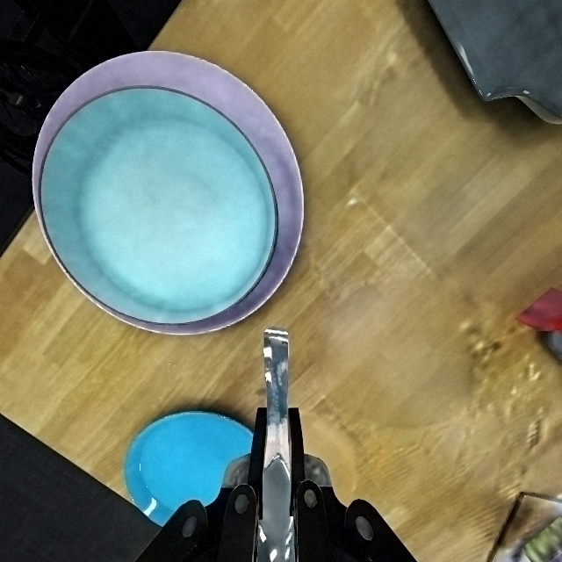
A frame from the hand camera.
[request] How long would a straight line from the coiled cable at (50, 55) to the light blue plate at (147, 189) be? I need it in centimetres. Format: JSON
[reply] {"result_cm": 25.2}
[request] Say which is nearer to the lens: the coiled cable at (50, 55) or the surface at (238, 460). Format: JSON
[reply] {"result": "surface at (238, 460)"}
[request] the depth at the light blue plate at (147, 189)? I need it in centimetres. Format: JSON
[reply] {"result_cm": 14.8}
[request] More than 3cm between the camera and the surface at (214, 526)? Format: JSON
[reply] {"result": true}
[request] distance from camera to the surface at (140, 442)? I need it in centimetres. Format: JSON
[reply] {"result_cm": 19.5}
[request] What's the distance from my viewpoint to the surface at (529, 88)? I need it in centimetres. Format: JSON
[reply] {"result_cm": 14.0}
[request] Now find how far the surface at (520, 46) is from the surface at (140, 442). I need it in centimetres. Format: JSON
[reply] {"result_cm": 53.2}
